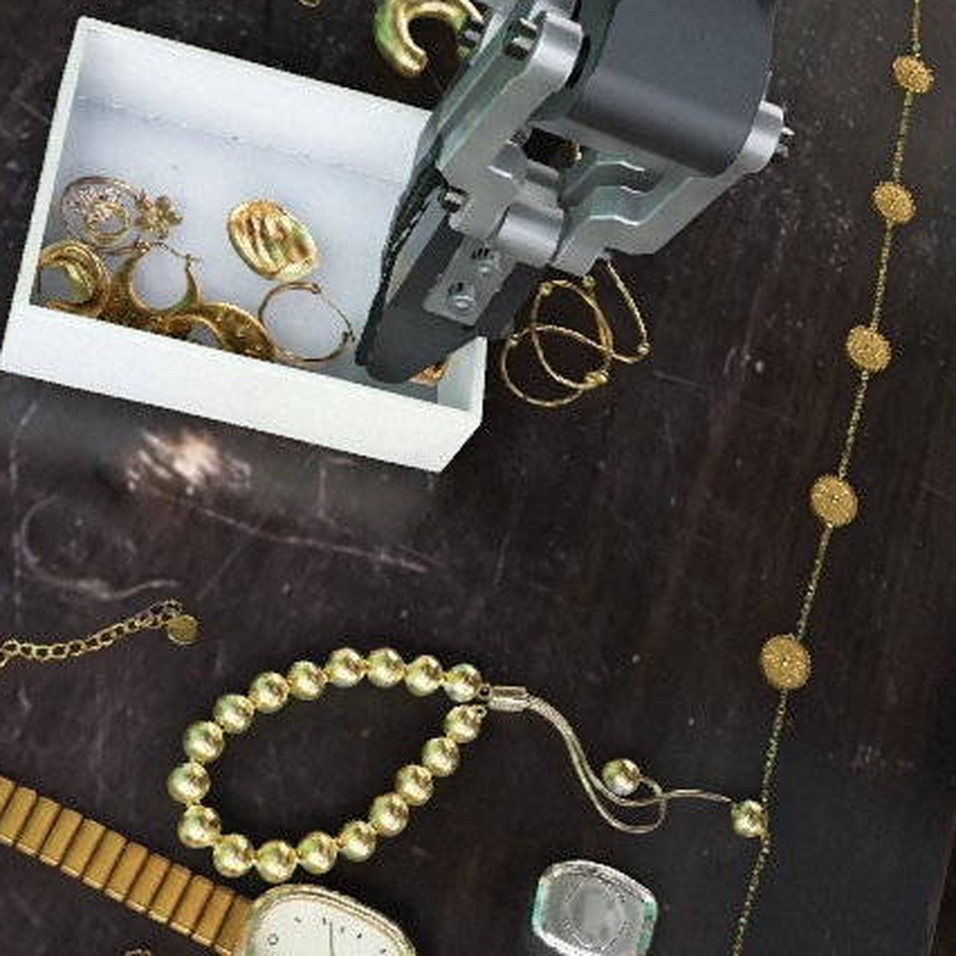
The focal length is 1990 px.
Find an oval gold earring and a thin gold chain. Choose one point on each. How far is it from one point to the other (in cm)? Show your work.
Oval gold earring: at (265, 243), depth ≈ 38.6 cm
Thin gold chain: at (591, 375), depth ≈ 39.9 cm
Difference across the image ≈ 6.8 cm
Depth difference = 39.9 - 38.6 = 1.3 cm
Straight-line distance = √(difference across the image² + depth difference²) = √(6.8² + 1.3²) = 6.9 cm
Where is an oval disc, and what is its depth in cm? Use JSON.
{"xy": [624, 909], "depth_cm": 35.5}
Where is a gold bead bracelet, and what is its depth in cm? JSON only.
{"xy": [755, 820], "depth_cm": 36.5}
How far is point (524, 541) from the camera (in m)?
0.382
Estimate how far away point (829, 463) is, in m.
0.416
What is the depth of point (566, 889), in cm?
35.2
